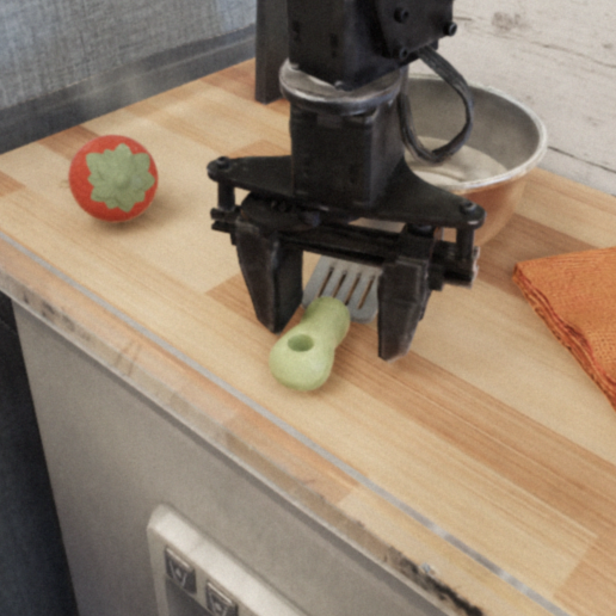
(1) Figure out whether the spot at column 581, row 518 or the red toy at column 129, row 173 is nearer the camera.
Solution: the spot at column 581, row 518
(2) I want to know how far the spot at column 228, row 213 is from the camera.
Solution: 333 millimeters
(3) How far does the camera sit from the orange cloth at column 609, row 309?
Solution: 366 millimeters
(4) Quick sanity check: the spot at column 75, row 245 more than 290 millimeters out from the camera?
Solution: yes
